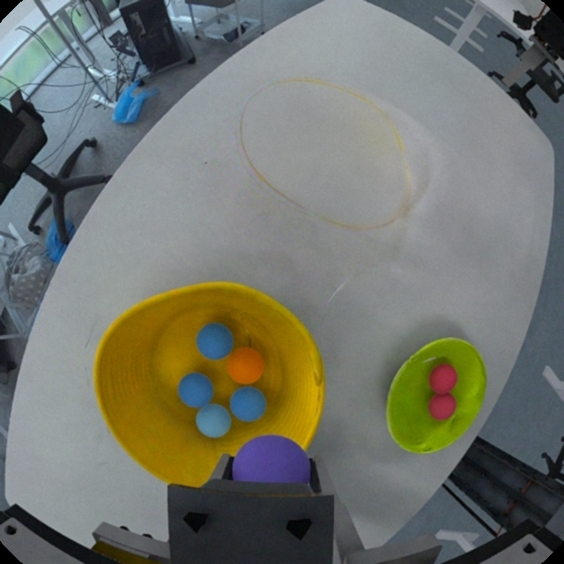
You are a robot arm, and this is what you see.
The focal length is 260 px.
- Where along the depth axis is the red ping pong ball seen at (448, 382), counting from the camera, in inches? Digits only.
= 10.3
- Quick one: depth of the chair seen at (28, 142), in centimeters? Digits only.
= 57.7
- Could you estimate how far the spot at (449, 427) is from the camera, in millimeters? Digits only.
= 268
